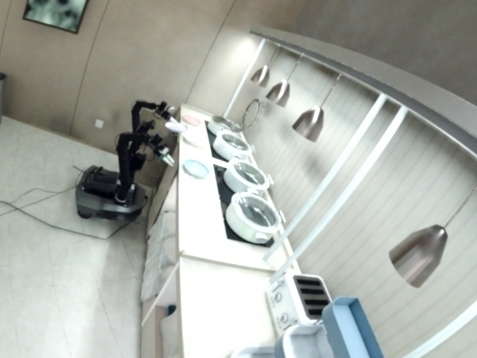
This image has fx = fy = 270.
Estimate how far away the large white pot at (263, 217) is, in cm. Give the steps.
True size ≈ 30.8 cm
Edges: (230, 204), (274, 232)
Size in the image = √((274 − 230)² + (232 − 204)²) = 52 px
Depth = focal length × true size ÷ size in the image = 270 × 30.8 ÷ 52 = 159.9 cm
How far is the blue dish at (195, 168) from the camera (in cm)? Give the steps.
True size ≈ 19.7 cm
Edges: (183, 162), (208, 174)
Size in the image = √((208 − 183)² + (174 − 162)²) = 28 px
Depth = focal length × true size ÷ size in the image = 270 × 19.7 ÷ 28 = 190.0 cm
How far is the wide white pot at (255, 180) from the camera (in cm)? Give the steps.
True size ≈ 30.7 cm
Edges: (227, 170), (265, 189)
Size in the image = √((265 − 227)² + (189 − 170)²) = 42 px
Depth = focal length × true size ÷ size in the image = 270 × 30.7 ÷ 42 = 197.4 cm
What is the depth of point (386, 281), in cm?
91.9
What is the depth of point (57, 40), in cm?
228.8
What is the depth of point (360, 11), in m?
1.549
